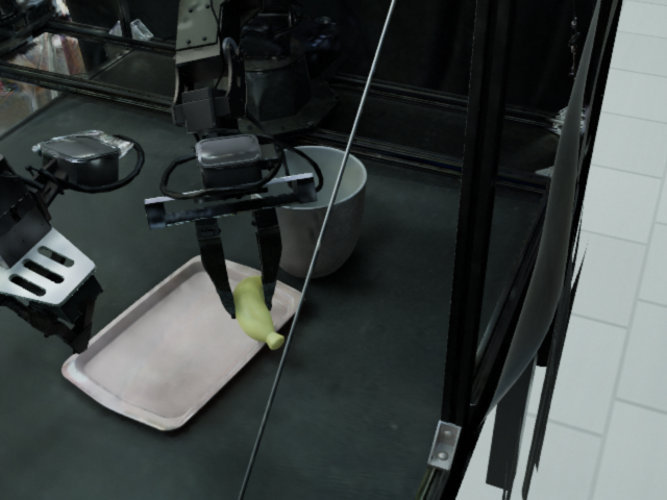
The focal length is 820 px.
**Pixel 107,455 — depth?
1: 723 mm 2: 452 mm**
1

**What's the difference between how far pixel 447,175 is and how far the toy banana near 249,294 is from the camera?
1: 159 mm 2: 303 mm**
2

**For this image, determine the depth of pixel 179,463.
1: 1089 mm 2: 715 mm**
2

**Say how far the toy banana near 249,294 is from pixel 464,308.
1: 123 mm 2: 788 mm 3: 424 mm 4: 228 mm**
4

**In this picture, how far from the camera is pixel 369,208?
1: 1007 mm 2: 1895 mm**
1

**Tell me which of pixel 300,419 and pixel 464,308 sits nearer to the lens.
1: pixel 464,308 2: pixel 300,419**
1

